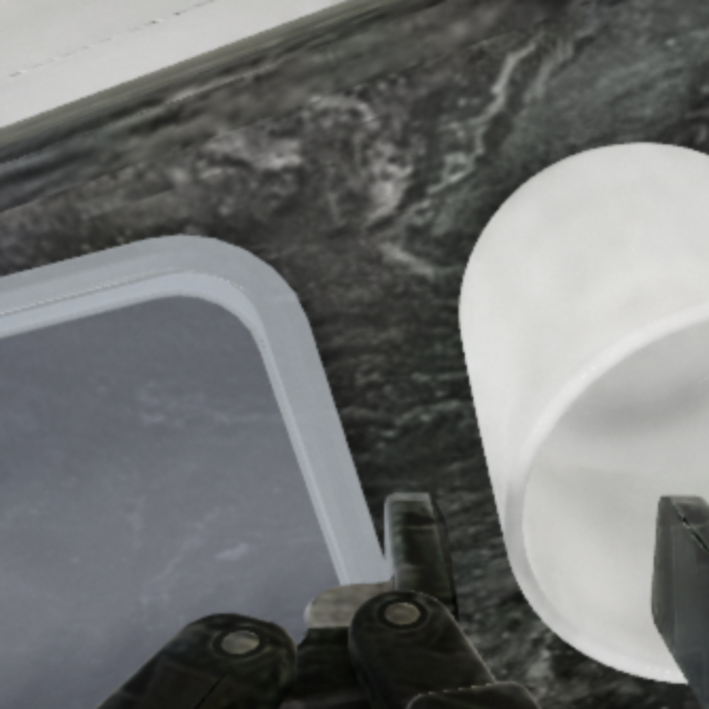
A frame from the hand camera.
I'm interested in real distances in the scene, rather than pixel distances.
Say how far the point at (656,614) is from the point at (555,5).
Answer: Approximately 12.7 centimeters.
please estimate depth for the point at (226,83)
Answer: I'd estimate 23.2 centimeters.
Depth reading at the point at (73,60)?
Answer: That's 41.0 centimeters.
How far off is the point at (682,370) from whoever took this picture?
Answer: I'd estimate 25.5 centimeters.
